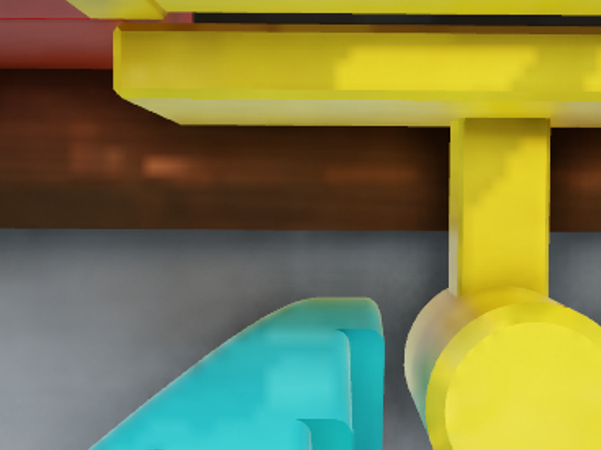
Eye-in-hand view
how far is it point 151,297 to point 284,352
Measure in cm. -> Estimated: 3.2 cm.
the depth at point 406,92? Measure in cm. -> Its depth is about 6.0 cm.
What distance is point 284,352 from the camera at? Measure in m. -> Depth: 0.061 m.
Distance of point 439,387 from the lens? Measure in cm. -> I'd say 6.3 cm.
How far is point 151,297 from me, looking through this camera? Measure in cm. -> Its depth is about 9.2 cm.
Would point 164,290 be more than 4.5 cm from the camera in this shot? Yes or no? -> Yes
